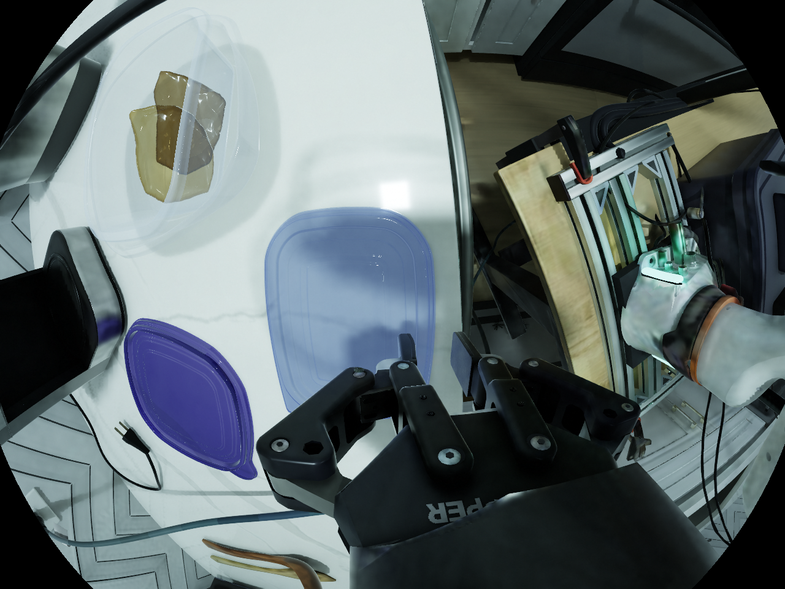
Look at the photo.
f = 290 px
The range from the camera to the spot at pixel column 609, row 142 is 29.8 cm.
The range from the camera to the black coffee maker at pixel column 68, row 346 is 17.5 cm.
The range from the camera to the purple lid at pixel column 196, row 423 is 23.1 cm.
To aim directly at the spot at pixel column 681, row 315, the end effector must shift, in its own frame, down.
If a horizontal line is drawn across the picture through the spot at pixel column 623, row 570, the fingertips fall above it.
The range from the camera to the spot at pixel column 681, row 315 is 23.0 cm.
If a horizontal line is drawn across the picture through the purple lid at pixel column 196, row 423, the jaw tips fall above it.
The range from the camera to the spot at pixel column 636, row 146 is 28.3 cm.
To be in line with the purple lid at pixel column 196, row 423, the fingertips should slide 22.3 cm to the left.
